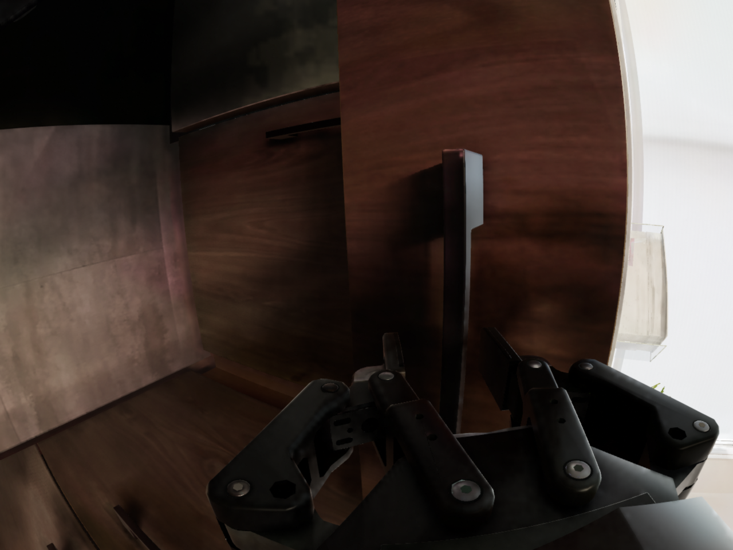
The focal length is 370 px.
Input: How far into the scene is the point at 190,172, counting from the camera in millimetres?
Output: 668 millimetres.
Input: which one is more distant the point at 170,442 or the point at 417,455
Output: The point at 170,442.
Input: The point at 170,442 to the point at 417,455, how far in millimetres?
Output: 582 millimetres.
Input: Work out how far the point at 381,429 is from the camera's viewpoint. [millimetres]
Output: 115 millimetres.
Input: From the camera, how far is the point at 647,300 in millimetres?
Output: 625 millimetres.
